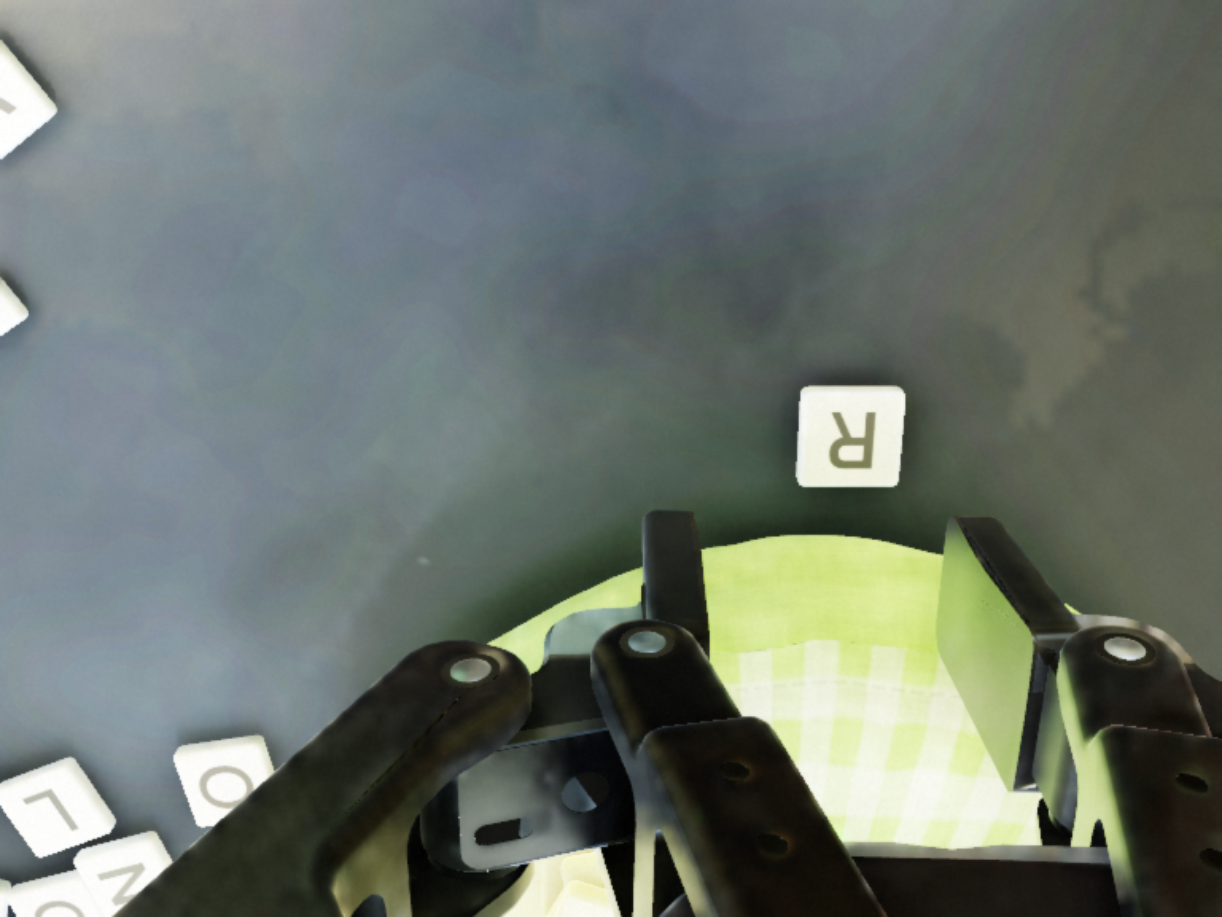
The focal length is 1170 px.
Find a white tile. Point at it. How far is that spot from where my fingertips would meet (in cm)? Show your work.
Where the fingertips would meet: pixel (815, 570), depth: about 17.2 cm
White tile: pixel (832, 438), depth: about 21.5 cm
Ahead = object depth - fingertip depth = 21.5 - 17.2 = 4.3 cm
Right of the fingertips: about 1.1 cm
Down from the fingertips: about -2.0 cm
Distance = sqrt(ahead^2 + right^2 + down^2) = sqrt(4.3^2 + 1.1^2 + (-2.0)^2) = 4.9 cm
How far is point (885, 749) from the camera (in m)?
0.183
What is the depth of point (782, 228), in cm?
20.6
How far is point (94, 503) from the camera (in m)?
0.227
